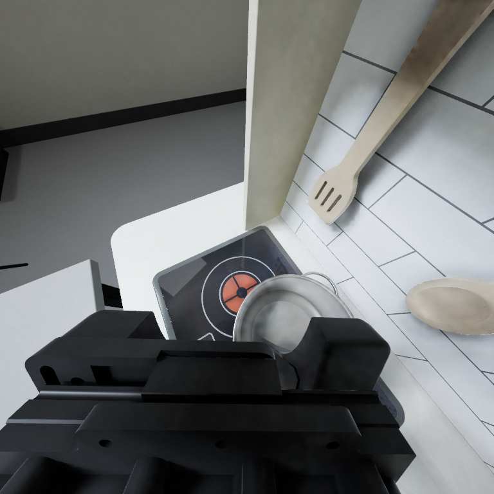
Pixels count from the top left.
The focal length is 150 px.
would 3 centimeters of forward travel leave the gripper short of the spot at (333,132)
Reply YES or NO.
YES

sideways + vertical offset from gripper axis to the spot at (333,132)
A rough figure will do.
It needs 9 centimeters right and 19 centimeters up.

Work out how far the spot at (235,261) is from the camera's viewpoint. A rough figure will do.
Looks like 23 centimeters.

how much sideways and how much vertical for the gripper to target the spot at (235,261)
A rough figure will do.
1 centimeter left and 4 centimeters up to line up with the spot at (235,261).

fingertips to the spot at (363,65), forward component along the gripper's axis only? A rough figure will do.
3 centimeters more.

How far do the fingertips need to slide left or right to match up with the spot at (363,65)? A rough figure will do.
Best guess: 9 centimeters right.

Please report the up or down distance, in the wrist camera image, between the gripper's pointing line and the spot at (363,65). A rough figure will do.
I'd say 22 centimeters up.

